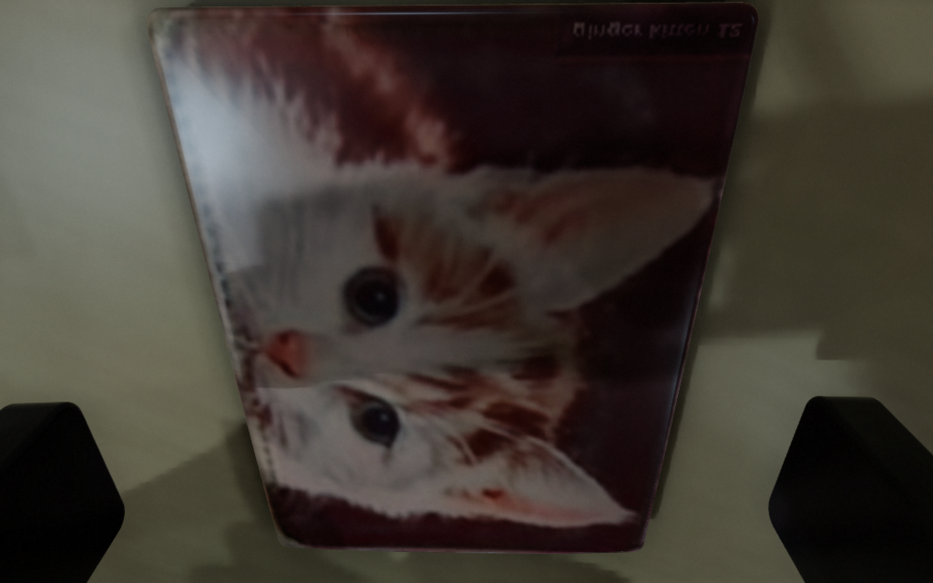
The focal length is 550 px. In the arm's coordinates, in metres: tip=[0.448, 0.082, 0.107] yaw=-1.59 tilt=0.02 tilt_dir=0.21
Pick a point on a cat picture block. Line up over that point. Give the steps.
Cat picture block: pixel (433, 287)
Where the gripper would land: (450, 357)
Error right in the image ≈ -0.002 m
Error up in the image ≈ 0.013 m
Image right, in the arm's axes = (cos(yaw), sin(yaw)) = (cos(-1.59), sin(-1.59)) = (-0.019, -1.000)
Image up, in the arm's axes = (-sin(yaw), cos(yaw)) = (1.000, -0.019)
Move = error right × image right + error up × image up = -0.002 × (-0.019, -1.000) + 0.013 × (1.000, -0.019) = (0.013, 0.002) m
New position = tip + move = (0.448, 0.082) + (0.013, 0.002) = (0.461, 0.084) m
Length of the move = √(0.013² + 0.002²) = 0.013 m
Lined up before the move (within 0.02 m)? 0.013 < 0.02, so yes
